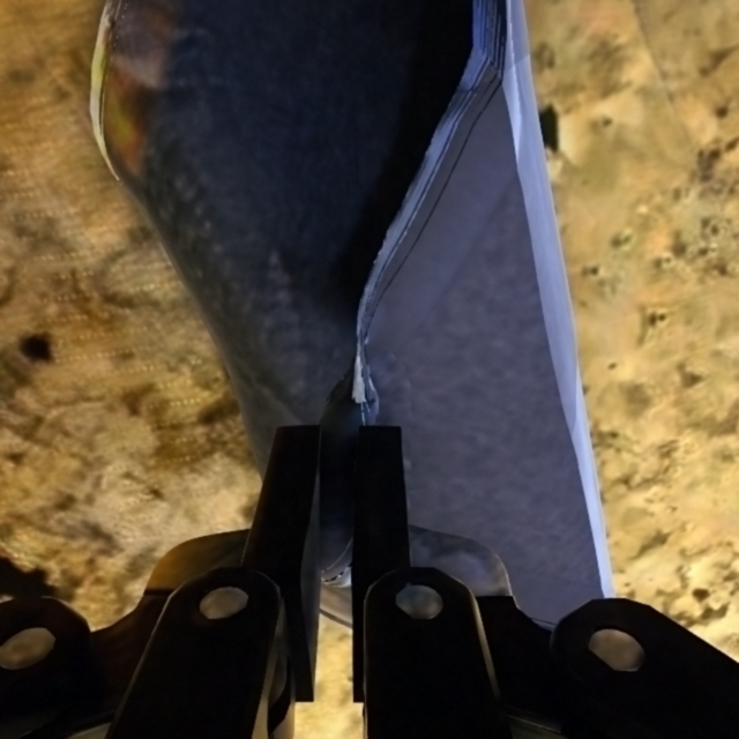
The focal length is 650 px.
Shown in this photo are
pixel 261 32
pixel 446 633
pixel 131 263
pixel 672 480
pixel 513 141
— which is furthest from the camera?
pixel 672 480

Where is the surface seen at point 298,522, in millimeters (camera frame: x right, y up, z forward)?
(-9, -20, 84)

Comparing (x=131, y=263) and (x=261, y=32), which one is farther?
(x=131, y=263)

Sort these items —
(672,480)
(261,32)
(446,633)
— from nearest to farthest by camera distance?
(446,633)
(261,32)
(672,480)

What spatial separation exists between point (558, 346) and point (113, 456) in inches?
4.46

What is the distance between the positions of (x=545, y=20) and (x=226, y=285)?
0.296ft

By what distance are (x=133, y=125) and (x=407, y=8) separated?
0.060 m

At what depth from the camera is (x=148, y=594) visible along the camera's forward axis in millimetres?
76

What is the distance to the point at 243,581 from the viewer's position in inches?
2.73

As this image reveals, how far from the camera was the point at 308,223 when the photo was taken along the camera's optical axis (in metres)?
0.143

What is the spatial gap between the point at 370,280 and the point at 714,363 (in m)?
0.119

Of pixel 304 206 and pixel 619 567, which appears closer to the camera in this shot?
pixel 304 206

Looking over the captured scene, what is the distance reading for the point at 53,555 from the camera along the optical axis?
176mm

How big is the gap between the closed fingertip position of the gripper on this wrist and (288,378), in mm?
48

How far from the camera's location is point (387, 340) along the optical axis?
0.370ft

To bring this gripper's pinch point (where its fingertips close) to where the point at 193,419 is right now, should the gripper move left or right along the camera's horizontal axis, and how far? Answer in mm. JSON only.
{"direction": "left", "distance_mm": 40}

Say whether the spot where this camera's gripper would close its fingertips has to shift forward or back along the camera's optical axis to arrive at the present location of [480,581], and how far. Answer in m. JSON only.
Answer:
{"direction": "back", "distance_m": 0.035}

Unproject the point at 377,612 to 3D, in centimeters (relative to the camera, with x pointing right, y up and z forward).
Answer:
(0.1, -2.4, 6.6)

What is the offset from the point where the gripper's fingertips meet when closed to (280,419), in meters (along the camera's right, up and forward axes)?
(-0.017, 0.006, 0.047)

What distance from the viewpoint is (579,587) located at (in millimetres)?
140

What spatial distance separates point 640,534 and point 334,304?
0.401 ft

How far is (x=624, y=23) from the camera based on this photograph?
0.144 meters

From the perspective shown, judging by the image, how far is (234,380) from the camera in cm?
15.6

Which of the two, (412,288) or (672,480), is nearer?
(412,288)

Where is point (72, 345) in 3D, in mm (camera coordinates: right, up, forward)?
(-70, 6, 155)

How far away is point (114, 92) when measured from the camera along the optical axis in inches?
5.10

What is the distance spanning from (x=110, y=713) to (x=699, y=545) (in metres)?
0.193
